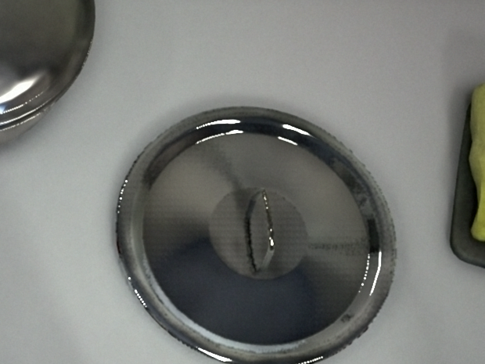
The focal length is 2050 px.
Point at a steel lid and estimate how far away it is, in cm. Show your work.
Position in the image: (269, 207)
Endpoints: (126, 173), (385, 302)
Size in pixels = √((385 − 126)² + (302 − 173)²) = 289 px
Actual size ≈ 10.0 cm
Distance = focal length × actual size ÷ size in pixels = 2050 × 10.0 ÷ 289 = 70.9 cm
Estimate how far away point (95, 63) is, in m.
0.731
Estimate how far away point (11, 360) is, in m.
0.685
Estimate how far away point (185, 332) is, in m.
0.694
